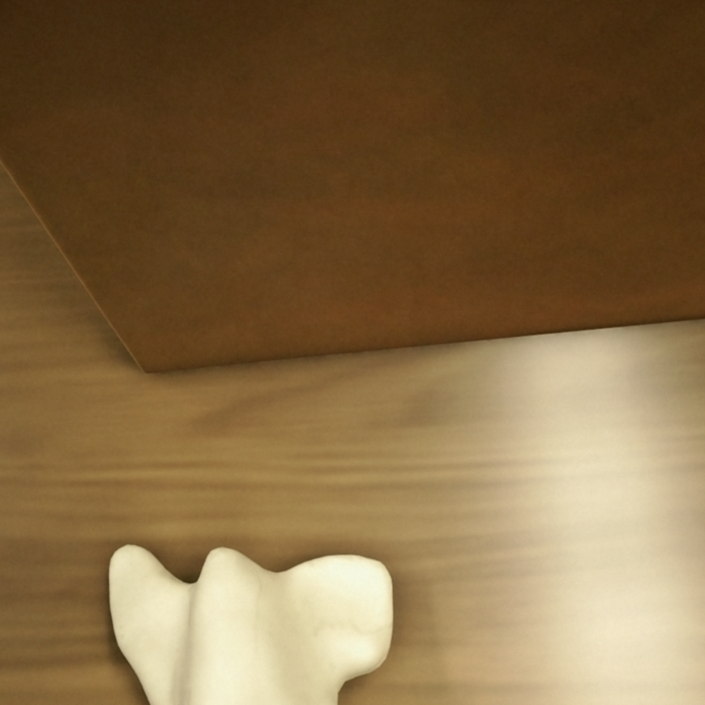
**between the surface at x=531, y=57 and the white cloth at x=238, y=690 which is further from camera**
the white cloth at x=238, y=690

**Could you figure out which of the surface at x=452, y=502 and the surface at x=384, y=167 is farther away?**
the surface at x=452, y=502

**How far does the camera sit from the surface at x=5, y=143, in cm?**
around 19.3 cm

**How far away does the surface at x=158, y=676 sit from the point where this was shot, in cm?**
around 26.7 cm

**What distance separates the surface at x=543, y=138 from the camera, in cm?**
around 21.4 cm

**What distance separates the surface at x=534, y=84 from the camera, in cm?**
around 19.4 cm

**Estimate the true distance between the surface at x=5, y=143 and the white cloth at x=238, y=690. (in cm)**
around 15.0 cm

